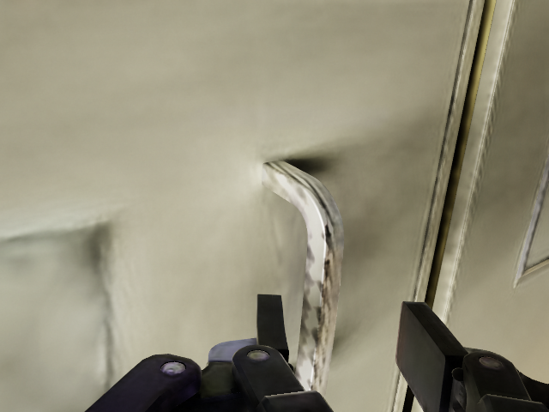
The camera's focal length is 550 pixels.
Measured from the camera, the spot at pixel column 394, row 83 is twenty centimetres away.
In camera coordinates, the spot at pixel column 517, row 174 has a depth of twenty-six centimetres.
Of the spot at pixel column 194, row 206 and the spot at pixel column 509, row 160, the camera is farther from the spot at pixel column 509, row 160.
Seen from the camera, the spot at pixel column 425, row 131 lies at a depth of twenty-two centimetres.
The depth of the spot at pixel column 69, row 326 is fifteen centimetres.
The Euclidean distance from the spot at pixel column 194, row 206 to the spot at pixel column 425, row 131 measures eleven centimetres.
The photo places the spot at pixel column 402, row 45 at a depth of nineteen centimetres.
